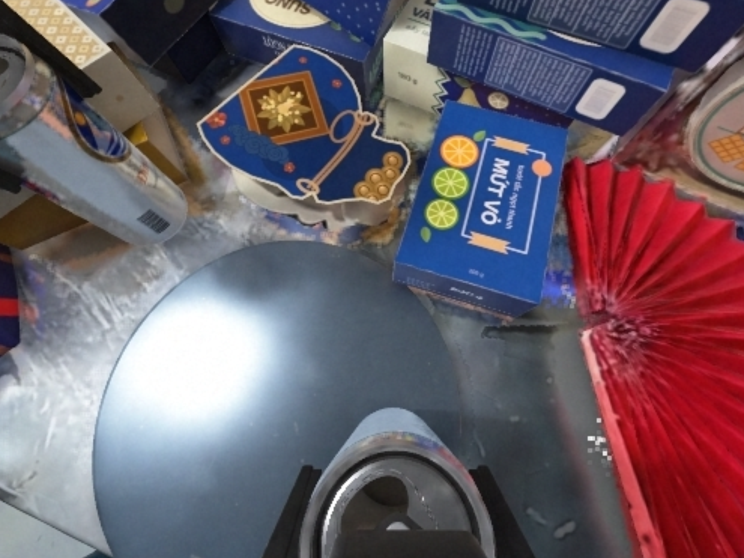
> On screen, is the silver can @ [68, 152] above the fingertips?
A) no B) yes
B) yes
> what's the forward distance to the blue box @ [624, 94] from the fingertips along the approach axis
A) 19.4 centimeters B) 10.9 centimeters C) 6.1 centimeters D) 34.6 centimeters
B) 10.9 centimeters
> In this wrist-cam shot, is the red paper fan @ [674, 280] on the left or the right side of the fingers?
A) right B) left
A) right
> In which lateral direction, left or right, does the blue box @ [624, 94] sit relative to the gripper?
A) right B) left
A) right
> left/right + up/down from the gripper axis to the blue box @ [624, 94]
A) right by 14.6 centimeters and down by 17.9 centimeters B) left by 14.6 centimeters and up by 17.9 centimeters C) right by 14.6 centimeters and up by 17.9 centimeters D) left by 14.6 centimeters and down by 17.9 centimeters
C) right by 14.6 centimeters and up by 17.9 centimeters
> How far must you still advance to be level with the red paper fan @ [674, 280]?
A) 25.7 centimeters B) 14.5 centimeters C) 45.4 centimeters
B) 14.5 centimeters
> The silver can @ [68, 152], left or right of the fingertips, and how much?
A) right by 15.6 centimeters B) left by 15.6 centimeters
B) left by 15.6 centimeters
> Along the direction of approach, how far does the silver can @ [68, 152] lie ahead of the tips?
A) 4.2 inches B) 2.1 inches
B) 2.1 inches
